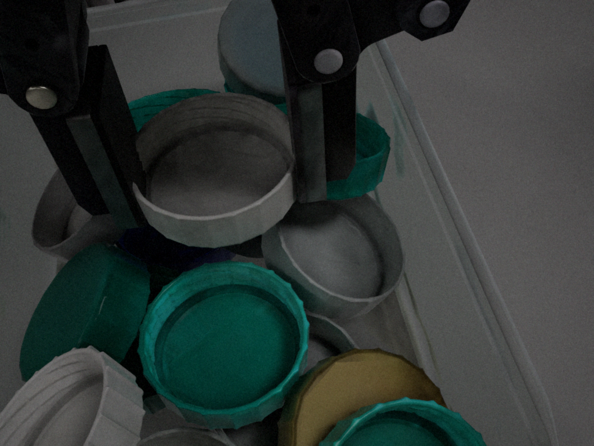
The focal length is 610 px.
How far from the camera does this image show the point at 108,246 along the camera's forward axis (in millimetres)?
157

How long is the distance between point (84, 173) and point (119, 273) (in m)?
0.029

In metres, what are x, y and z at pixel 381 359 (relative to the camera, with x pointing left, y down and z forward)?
(-0.019, 0.031, 0.140)

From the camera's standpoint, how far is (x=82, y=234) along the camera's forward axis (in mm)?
168

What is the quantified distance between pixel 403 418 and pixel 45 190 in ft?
0.429

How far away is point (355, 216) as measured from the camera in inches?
7.29

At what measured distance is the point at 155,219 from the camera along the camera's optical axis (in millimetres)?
135

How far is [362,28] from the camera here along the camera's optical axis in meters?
0.111

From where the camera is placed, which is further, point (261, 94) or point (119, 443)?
point (261, 94)

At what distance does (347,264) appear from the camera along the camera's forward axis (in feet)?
0.575

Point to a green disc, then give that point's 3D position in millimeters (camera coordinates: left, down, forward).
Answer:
[220, 359], at (19, 34, 152)

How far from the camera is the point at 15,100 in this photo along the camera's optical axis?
10.7cm

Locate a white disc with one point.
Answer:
[193, 158]

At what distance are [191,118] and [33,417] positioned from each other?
80 millimetres

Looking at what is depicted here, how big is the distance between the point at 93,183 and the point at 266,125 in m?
0.045

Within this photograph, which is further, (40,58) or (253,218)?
(253,218)

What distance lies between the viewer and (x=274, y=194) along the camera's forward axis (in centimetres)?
13.2

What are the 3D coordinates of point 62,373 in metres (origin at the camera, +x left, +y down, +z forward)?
(0.053, 0.034, 0.140)
